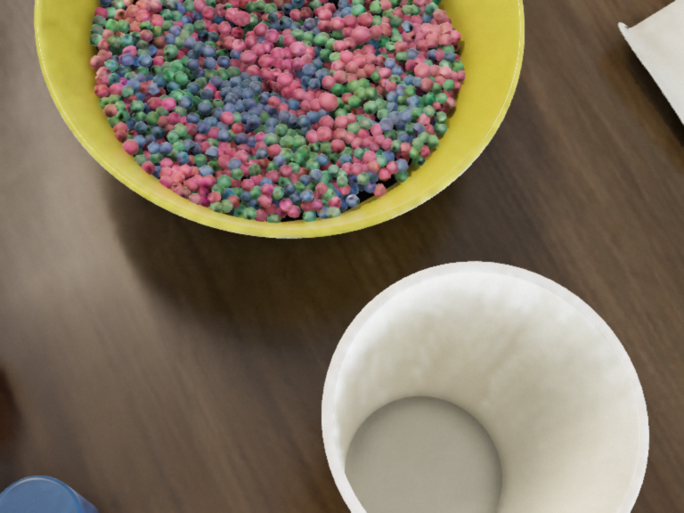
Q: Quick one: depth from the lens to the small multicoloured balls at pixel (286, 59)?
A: ~44.0 centimeters.
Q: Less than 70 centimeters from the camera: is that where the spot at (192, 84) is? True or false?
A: True.
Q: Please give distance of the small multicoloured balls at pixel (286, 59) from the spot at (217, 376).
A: ~12.5 centimeters.
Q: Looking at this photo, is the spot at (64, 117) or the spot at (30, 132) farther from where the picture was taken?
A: The spot at (30, 132).
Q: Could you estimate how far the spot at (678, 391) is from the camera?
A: ~44.1 centimeters.
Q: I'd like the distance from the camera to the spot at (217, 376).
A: ~42.9 centimeters.
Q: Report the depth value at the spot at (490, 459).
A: ~42.2 centimeters.
